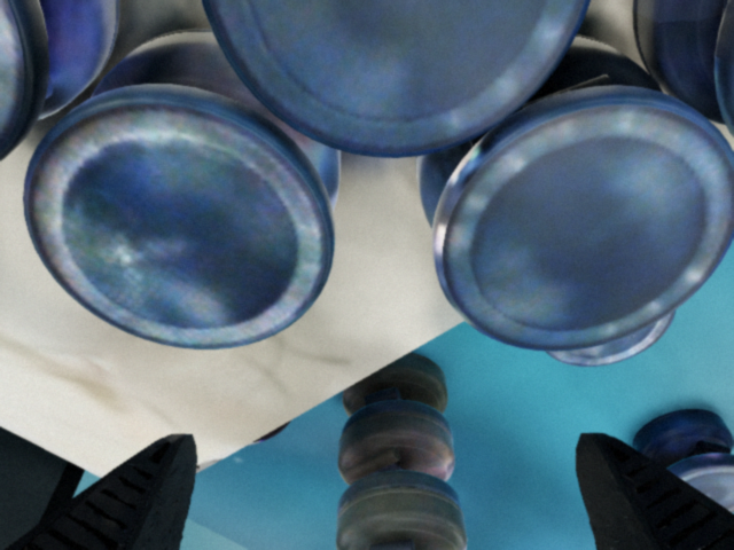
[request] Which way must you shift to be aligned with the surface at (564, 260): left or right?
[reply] right
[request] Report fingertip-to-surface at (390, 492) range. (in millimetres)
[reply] 154 mm
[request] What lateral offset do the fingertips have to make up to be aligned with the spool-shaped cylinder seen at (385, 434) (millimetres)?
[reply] 5 mm right
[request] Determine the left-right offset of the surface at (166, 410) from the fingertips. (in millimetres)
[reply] 79 mm left
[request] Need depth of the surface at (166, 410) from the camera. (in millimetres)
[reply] 212 mm
